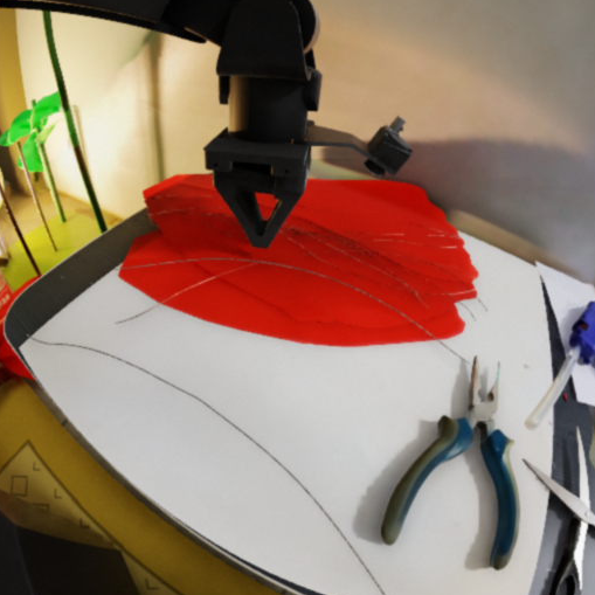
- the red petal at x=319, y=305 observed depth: 10.3 inches.
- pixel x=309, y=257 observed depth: 12.0 inches.
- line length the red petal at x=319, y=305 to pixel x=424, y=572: 8.1 inches.
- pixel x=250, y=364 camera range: 8.7 inches.
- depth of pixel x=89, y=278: 10.8 inches.
